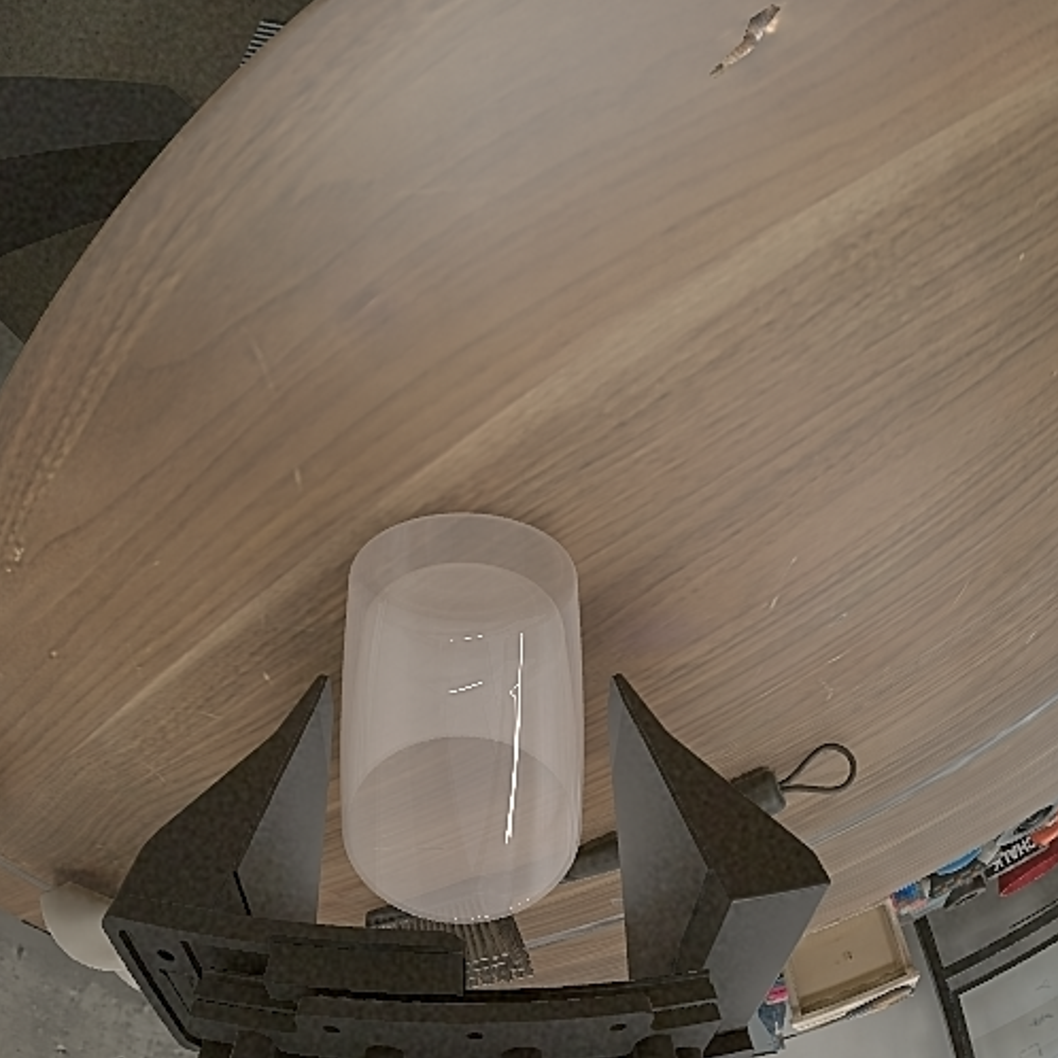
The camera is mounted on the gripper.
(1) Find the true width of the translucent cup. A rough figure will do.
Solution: 0.06 m
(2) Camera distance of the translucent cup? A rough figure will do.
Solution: 0.13 m
